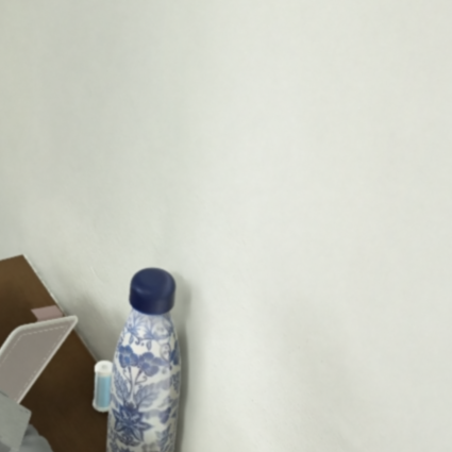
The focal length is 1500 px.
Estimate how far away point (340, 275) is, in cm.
127.5
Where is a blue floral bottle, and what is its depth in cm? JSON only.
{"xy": [153, 392], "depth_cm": 156.5}
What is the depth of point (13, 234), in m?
2.014
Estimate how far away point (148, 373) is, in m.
1.551
